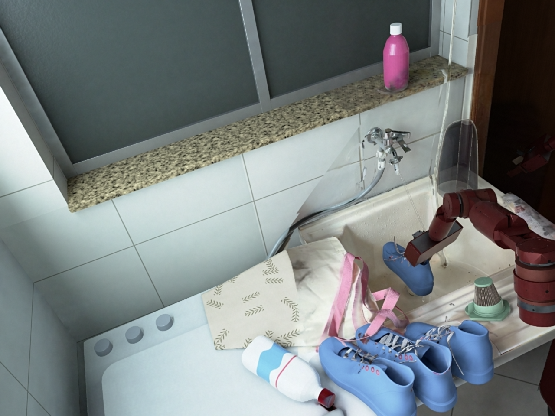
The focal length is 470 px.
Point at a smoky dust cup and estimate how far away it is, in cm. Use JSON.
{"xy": [460, 141], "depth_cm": 126.7}
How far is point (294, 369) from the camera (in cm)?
98.8
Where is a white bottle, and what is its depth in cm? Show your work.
Position in the image: (303, 385)
Edges: (247, 346), (319, 393)
Size in pixels = sqrt((319 - 247)^2 + (393 - 346)^2) = 86 px
Real size: about 19.1 cm
Distance from the camera = focal length * real size / size in pixels = 470 * 19.1 / 86 = 104.4 cm
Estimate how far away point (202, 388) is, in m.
1.05
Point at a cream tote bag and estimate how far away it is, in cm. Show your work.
Position in the image: (321, 300)
Edges: (208, 321), (367, 283)
Size in pixels = sqrt((367 - 208)^2 + (321 - 283)^2) = 163 px
Real size: about 41.3 cm
Distance from the camera = focal length * real size / size in pixels = 470 * 41.3 / 163 = 119.1 cm
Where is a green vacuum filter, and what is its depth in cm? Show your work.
Position in the image: (496, 310)
Edges: (487, 277), (487, 320)
Size in pixels = 320 - 277 = 43 px
Real size: about 10.2 cm
Distance from the camera = focal length * real size / size in pixels = 470 * 10.2 / 43 = 111.5 cm
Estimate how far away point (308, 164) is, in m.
1.30
